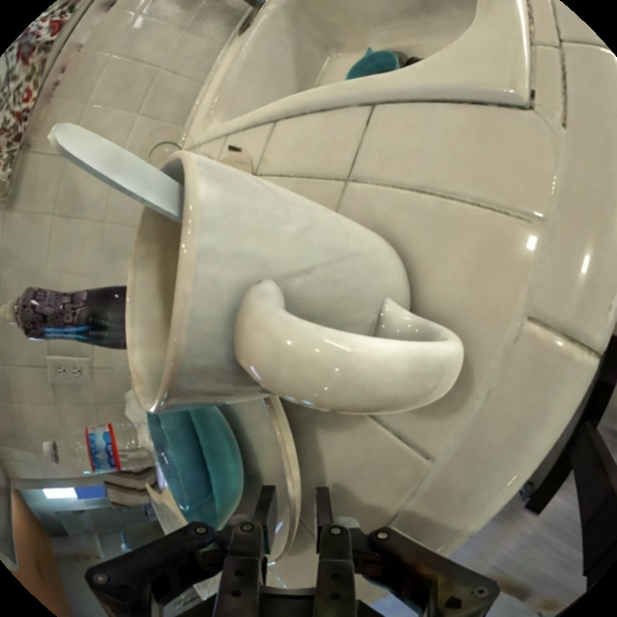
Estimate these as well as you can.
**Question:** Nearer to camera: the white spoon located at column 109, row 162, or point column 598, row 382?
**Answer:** the white spoon located at column 109, row 162

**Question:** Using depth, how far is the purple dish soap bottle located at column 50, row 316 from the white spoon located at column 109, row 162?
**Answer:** 286 mm

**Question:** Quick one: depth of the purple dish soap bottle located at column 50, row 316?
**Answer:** 196 mm

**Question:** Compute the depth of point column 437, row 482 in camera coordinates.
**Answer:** 98 mm

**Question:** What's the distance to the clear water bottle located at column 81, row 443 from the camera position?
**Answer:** 221 mm

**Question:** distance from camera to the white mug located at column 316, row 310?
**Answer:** 73 mm

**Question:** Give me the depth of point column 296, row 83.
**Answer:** 422 mm

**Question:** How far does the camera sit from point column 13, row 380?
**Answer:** 345 mm

